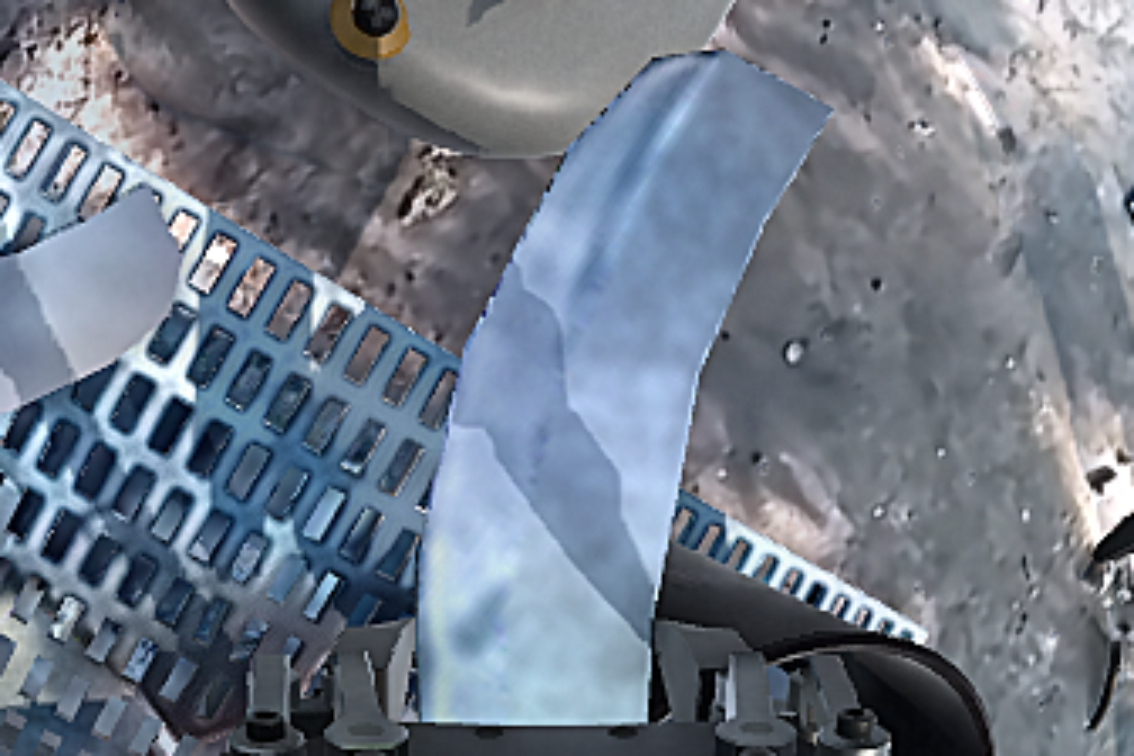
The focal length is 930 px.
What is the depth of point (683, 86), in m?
0.237
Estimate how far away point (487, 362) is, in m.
0.227
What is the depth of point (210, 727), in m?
0.400
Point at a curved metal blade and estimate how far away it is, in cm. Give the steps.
Position in the image: (538, 426)
Endpoints: (462, 351), (691, 421)
Apparent span = √((691 − 462)² + (421 − 351)²) = 239 px
True span ≈ 5.9 cm
Depth = focal length × true span ÷ apparent span = 930 × 5.9 ÷ 239 = 23.0 cm
